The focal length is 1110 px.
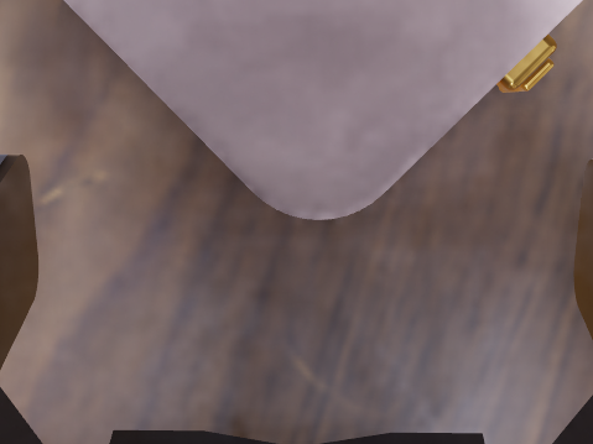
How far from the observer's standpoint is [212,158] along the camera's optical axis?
195mm

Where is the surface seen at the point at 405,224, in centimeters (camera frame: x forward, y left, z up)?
(19.5, -1.9, 0.0)

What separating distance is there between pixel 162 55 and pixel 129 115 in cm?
5.3

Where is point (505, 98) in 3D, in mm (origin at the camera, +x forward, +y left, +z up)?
(193, -37, 22)

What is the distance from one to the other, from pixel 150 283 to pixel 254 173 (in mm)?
60

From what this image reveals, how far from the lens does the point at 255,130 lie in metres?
0.143

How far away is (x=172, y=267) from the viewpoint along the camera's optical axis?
0.646 ft

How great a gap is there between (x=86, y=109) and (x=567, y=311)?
92 millimetres

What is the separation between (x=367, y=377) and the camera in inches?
7.81

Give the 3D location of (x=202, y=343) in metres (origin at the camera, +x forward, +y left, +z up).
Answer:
(0.198, 0.017, -0.021)

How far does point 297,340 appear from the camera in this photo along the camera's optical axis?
7.79 inches

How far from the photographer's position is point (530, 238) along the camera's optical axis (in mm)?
195

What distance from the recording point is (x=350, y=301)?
197mm

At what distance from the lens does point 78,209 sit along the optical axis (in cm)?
19.6

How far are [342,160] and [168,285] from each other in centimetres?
6.4

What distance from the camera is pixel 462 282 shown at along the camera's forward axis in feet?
0.644
